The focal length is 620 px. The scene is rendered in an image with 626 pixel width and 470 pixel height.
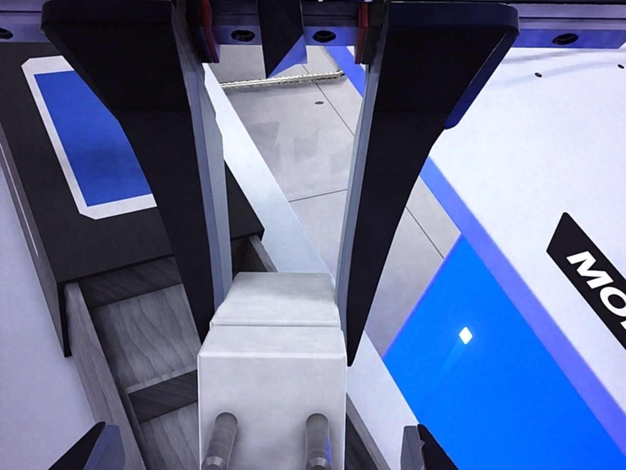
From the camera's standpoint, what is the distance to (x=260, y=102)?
5.036 feet

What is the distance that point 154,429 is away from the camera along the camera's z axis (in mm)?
207

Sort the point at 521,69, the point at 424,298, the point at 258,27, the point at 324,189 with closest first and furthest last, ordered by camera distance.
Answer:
the point at 258,27 < the point at 521,69 < the point at 424,298 < the point at 324,189

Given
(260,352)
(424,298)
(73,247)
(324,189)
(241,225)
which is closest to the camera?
(260,352)

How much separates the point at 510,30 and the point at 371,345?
16.3 centimetres

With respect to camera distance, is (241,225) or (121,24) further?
(241,225)

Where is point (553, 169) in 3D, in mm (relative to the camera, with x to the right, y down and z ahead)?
(147, -40, 379)

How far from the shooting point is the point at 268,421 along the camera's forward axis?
10.9 centimetres

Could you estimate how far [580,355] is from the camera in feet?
0.948

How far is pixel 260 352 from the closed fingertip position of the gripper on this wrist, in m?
0.016

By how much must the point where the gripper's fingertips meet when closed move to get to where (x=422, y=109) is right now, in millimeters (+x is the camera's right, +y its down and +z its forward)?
(32, -63, 28)

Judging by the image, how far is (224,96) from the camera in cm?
34.4

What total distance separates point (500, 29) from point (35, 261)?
186 mm

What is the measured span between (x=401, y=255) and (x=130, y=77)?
3.962ft

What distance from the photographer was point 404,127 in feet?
0.439

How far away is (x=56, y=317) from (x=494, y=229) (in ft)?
0.726

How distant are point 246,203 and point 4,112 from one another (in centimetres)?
9.5

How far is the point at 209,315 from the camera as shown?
0.441 ft

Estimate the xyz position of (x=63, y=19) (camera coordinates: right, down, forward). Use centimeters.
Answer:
(-4.9, -4.2, 12.1)

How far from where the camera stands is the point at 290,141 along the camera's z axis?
1.466m

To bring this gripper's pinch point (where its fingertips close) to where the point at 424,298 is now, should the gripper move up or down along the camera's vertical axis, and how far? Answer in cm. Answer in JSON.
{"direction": "down", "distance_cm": 3.0}

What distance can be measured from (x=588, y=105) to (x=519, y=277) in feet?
0.632

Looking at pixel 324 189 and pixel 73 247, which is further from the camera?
pixel 324 189

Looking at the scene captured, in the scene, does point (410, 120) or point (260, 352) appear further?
point (410, 120)

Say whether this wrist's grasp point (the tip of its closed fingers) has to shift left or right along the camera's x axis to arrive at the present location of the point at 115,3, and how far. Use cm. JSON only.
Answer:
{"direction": "left", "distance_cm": 3.1}

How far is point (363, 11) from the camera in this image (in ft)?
0.473

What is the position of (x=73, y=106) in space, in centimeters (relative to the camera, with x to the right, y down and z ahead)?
(-9.2, -4.9, 23.8)
